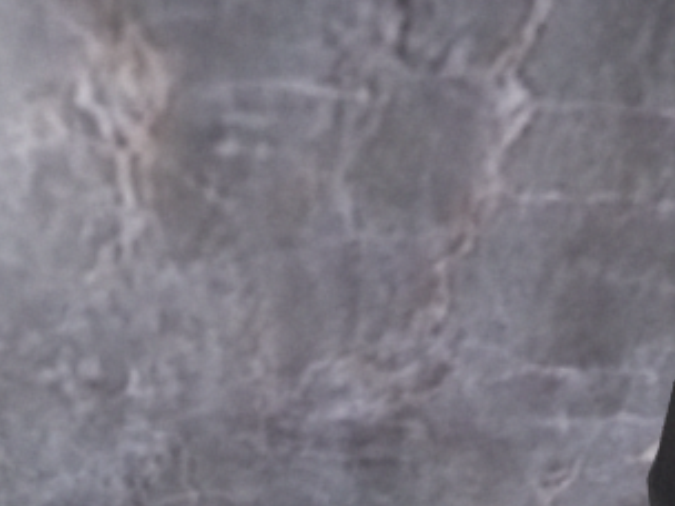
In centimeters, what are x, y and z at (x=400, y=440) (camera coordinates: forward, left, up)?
(18.6, -0.8, -2.3)

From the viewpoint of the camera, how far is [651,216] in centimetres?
17.0

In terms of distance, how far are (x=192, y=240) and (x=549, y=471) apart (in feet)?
0.188

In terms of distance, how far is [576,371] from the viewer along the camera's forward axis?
0.182 meters

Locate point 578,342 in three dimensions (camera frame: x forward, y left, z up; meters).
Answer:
(0.180, -0.028, -0.011)

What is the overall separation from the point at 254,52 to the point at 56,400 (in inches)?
2.05

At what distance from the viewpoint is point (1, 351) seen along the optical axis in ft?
0.568

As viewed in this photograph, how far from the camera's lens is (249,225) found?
0.544 ft

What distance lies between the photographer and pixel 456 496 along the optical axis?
193 mm

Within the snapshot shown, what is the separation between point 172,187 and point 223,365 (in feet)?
0.084

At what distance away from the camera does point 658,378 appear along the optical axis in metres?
0.184

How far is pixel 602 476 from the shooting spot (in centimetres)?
19.3

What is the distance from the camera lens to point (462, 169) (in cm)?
16.4

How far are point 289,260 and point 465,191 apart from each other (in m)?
0.021

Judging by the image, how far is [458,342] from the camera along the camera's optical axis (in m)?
0.178

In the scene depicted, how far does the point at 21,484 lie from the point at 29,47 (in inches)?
2.42

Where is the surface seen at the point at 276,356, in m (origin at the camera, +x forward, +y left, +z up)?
(0.177, 0.007, -0.012)
